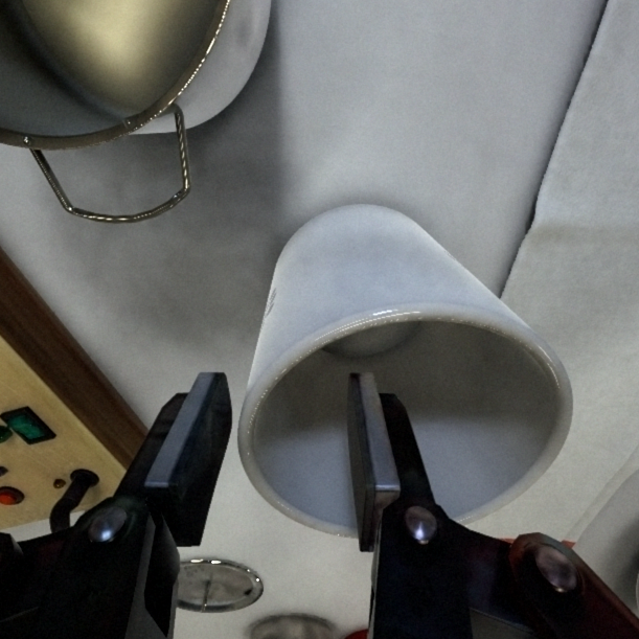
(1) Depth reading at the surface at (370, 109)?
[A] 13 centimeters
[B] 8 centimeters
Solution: A
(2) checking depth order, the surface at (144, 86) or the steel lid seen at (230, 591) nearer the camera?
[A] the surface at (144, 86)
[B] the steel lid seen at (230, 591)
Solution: A
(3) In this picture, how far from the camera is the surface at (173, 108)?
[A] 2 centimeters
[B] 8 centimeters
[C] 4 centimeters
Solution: B
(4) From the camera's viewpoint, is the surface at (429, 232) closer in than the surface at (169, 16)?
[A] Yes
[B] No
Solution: B
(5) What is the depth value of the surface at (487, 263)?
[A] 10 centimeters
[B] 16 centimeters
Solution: B
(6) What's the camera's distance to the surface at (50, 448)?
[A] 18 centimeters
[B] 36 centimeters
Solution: A
